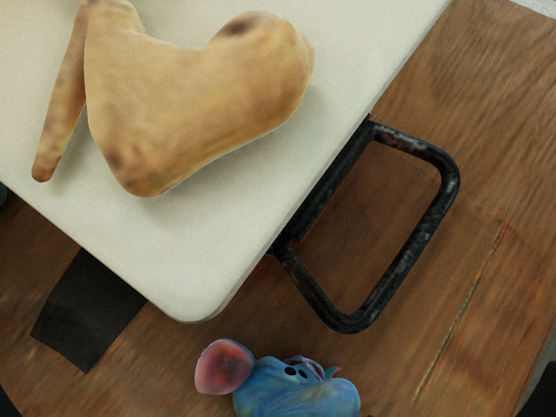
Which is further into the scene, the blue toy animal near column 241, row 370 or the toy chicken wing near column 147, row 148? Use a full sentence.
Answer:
Between the toy chicken wing near column 147, row 148 and the blue toy animal near column 241, row 370, the one that lies farther from the camera is the blue toy animal.
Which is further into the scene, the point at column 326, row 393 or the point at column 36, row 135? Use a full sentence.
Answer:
Between the point at column 36, row 135 and the point at column 326, row 393, the one that lies farther from the camera is the point at column 326, row 393.
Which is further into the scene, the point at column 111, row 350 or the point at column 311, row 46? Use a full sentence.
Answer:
Between the point at column 311, row 46 and the point at column 111, row 350, the one that lies farther from the camera is the point at column 111, row 350.
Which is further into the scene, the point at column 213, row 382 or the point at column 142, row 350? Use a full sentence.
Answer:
Between the point at column 142, row 350 and the point at column 213, row 382, the one that lies farther from the camera is the point at column 142, row 350.
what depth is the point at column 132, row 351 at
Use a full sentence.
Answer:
The point at column 132, row 351 has a depth from the camera of 17 cm.
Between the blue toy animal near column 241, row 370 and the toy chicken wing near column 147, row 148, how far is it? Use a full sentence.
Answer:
The estimated distance from the blue toy animal near column 241, row 370 to the toy chicken wing near column 147, row 148 is 11 cm.
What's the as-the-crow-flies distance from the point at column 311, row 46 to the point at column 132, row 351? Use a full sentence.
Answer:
The vector from the point at column 311, row 46 to the point at column 132, row 351 has a length of 16 cm.
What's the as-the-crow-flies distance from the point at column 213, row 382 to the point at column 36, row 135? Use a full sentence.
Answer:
The segment joining the point at column 213, row 382 and the point at column 36, row 135 has a length of 12 cm.
